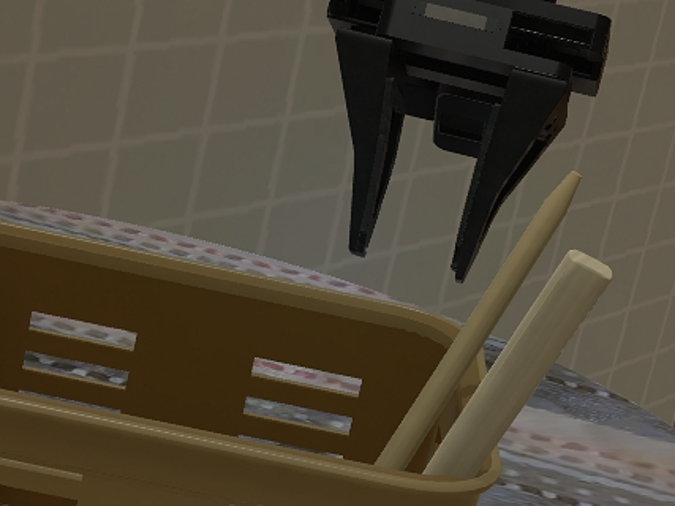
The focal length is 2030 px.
Could you estimate how far the chopstick at (x=543, y=350) is from the camera? Round it.
Answer: 32 cm
Could you estimate how far pixel (x=323, y=468) is from the camera? Round it.
Answer: 32 cm
Could you estimate how far pixel (x=130, y=465) is from the camera? Round it.
Answer: 32 cm
Could you estimate how far pixel (x=108, y=391) is from the camera? Round it.
Answer: 41 cm
Could you estimate how far pixel (x=375, y=177) is from the camera? Round it.
Answer: 73 cm
